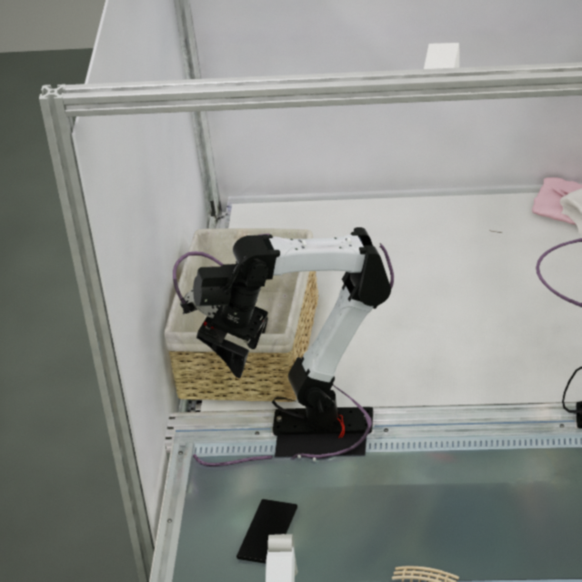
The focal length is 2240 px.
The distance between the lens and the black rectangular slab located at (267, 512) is 4.30 metres.
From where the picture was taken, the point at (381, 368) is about 4.62 metres away.
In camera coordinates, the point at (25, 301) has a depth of 6.13 metres.
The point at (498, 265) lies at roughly 4.84 metres from the camera.
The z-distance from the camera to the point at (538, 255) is 4.85 metres.
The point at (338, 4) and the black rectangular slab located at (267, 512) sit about 1.16 metres from each other.
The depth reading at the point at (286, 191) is 5.13 metres.
